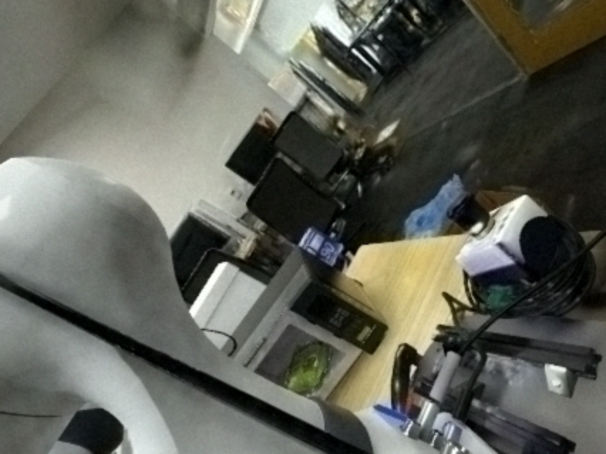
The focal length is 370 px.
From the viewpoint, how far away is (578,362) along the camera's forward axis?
0.260m

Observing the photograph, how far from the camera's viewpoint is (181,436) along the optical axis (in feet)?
0.670

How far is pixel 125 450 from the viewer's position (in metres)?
0.229

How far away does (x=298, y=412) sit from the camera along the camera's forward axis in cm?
24.9

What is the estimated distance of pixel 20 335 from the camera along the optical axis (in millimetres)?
195

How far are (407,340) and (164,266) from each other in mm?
695

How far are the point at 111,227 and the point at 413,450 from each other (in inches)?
9.55

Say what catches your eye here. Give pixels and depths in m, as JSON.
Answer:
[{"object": "green noodle packet", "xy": [315, 355], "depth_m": 0.952}, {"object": "emergency stop button box", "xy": [497, 254], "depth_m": 0.336}, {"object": "white box", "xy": [211, 296], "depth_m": 1.461}]

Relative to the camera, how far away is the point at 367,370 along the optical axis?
87.5 centimetres

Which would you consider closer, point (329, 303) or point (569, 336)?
point (569, 336)

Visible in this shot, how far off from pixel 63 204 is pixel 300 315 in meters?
0.670

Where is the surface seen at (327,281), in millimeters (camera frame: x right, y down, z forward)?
(77, 142, 900)

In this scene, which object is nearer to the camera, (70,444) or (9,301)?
(9,301)

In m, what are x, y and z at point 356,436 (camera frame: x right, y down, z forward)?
(0.041, 0.152, 0.246)

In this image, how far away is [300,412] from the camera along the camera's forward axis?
251 mm

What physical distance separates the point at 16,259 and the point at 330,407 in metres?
0.206

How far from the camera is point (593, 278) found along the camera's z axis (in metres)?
0.317

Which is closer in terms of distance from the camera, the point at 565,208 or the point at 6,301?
the point at 6,301
